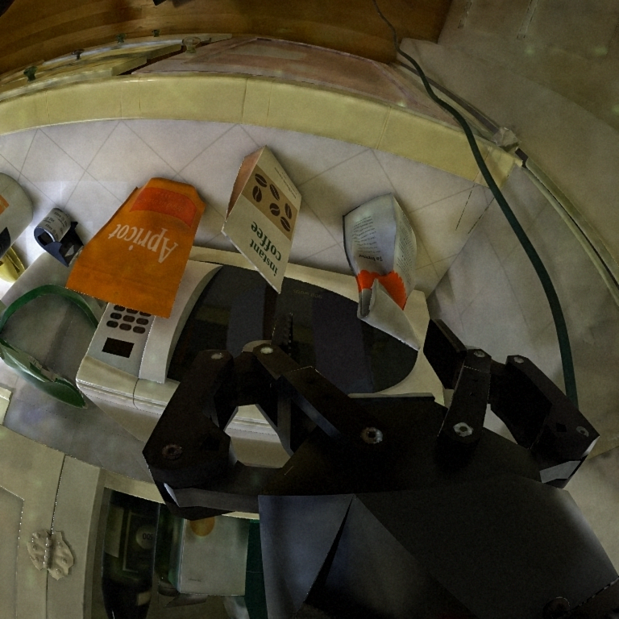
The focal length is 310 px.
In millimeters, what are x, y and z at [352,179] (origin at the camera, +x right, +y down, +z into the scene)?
(53, -159, 351)

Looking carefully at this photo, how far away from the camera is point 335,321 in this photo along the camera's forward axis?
0.398 meters

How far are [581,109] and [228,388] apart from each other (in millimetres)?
407

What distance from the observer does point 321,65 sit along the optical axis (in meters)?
0.485

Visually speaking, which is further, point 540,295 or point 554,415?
point 540,295

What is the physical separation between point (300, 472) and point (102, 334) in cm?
34.2

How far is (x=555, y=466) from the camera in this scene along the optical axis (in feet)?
0.218

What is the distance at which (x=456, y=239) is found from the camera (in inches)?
16.18

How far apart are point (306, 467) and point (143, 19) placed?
1429 mm

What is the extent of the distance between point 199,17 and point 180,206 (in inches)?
40.56

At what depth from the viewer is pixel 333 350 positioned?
372 millimetres

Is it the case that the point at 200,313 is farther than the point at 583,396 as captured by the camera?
Yes

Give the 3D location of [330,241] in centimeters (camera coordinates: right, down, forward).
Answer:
(2.9, -9.7, 43.3)

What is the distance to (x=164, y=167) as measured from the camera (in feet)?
1.109

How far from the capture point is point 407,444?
75 mm

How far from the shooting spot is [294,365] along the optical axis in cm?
10.7

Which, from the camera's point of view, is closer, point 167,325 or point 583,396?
point 583,396
